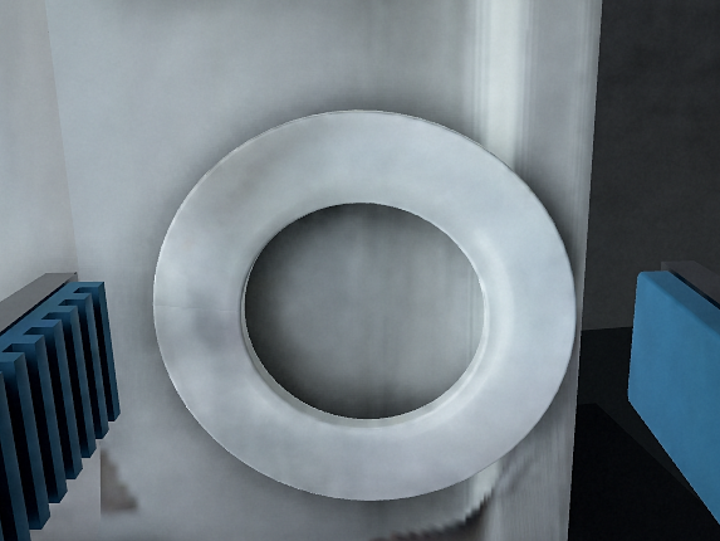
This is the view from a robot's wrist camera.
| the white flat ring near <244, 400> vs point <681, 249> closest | The white flat ring near <244, 400> |
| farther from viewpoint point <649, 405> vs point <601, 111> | Point <601, 111> |
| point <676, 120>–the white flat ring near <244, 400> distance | 575mm |
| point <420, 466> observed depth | 98mm |
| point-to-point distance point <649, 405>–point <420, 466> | 31mm |
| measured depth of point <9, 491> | 61mm |
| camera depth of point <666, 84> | 580mm |
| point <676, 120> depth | 589mm |
